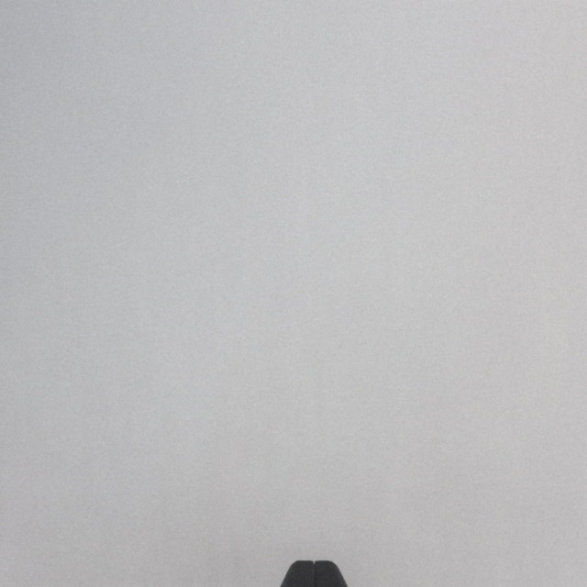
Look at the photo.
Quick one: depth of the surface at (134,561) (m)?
0.149 metres
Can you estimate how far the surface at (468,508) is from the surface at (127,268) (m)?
0.087 metres
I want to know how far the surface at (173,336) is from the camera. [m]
0.138 metres
